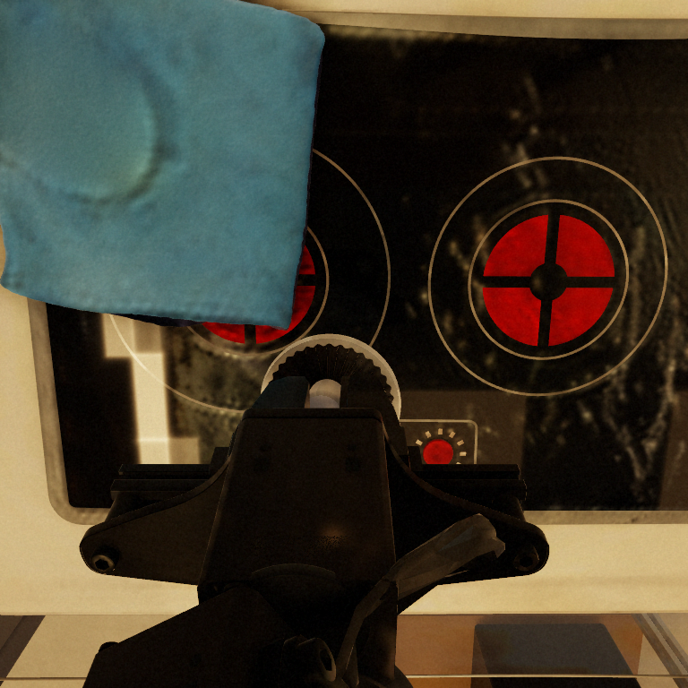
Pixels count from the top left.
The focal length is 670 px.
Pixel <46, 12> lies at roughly 0.22 m from the camera.
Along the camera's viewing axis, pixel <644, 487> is 0.28 m out.
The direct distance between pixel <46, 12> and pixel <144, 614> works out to 0.24 m.
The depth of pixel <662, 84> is 0.24 m.
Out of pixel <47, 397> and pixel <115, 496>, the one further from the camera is pixel <47, 397>.
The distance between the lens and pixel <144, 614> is 0.30 m.
